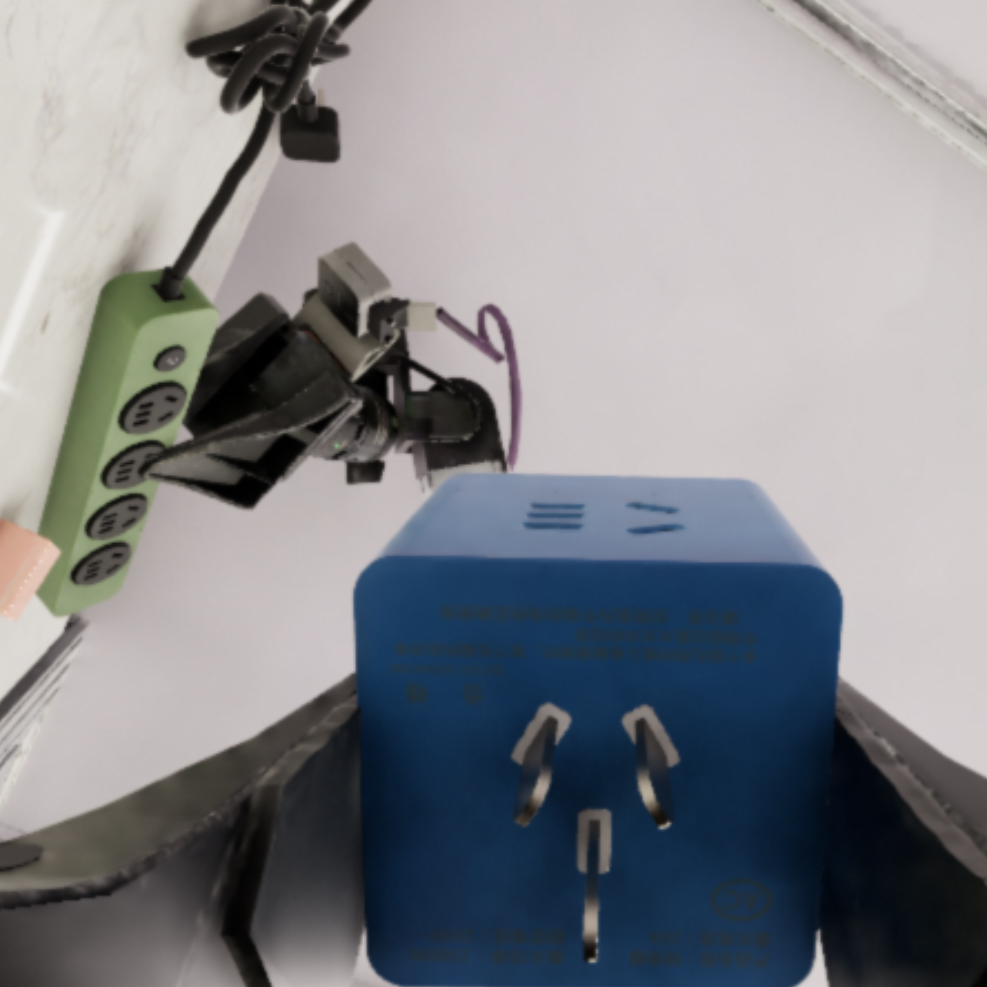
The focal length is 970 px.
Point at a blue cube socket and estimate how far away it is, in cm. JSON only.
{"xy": [659, 799], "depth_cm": 10.5}
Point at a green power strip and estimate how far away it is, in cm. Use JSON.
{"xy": [103, 452], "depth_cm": 50.4}
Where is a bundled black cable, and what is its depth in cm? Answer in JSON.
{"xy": [276, 58], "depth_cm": 45.1}
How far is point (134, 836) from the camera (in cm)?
7.8
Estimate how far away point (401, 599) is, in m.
0.117
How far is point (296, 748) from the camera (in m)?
0.104
